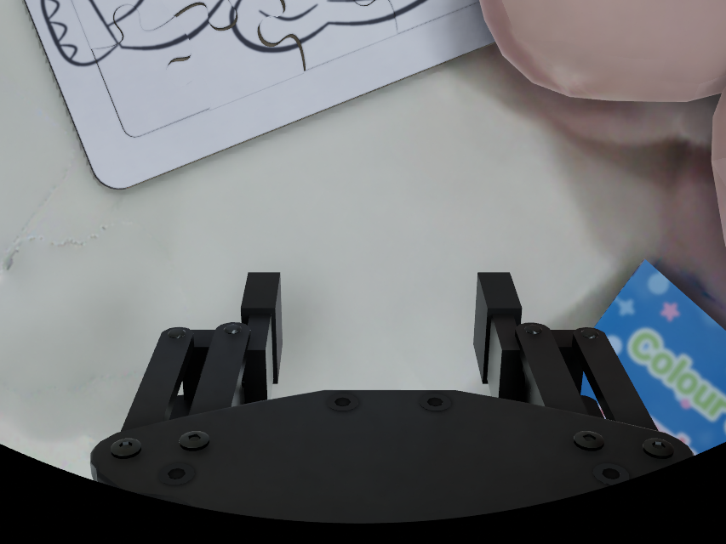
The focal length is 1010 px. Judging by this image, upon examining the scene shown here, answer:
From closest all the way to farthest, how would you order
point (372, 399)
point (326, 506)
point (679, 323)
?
point (326, 506)
point (372, 399)
point (679, 323)

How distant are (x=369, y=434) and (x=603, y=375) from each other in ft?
0.155

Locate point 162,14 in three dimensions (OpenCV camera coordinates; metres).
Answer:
(-0.057, -0.073, 0.283)

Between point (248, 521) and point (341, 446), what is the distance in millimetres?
137

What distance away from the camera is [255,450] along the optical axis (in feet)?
0.496

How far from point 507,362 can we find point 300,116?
0.122 meters

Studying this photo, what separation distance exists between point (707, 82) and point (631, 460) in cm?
14.0

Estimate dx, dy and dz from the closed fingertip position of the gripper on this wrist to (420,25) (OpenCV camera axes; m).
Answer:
(0.013, -0.078, 0.067)

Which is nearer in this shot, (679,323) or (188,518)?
(188,518)

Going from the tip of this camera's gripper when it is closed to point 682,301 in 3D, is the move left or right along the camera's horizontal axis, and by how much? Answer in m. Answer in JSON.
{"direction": "right", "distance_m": 0.085}

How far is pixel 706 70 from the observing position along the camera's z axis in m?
0.254

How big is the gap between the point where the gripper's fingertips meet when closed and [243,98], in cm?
9.5

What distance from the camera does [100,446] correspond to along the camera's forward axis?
152mm

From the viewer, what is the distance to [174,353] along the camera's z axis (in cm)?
18.3

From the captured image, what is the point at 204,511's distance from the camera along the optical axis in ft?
0.057

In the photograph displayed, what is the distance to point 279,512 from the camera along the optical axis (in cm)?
13.8

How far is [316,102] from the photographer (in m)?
0.285

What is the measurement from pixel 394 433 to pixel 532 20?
13.5cm

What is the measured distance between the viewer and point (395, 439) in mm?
154

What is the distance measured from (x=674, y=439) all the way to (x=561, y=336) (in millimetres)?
44

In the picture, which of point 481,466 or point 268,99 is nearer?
point 481,466

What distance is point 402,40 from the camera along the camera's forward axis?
28.5cm

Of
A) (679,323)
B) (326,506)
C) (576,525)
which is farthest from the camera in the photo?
(679,323)

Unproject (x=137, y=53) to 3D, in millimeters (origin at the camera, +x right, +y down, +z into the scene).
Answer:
(-64, -62, 284)

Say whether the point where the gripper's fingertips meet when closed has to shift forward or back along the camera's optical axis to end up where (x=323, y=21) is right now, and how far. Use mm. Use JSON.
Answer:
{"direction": "forward", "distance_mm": 66}

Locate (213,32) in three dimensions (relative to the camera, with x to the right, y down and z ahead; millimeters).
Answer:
(-42, -68, 284)

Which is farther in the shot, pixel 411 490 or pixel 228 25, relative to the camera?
pixel 228 25
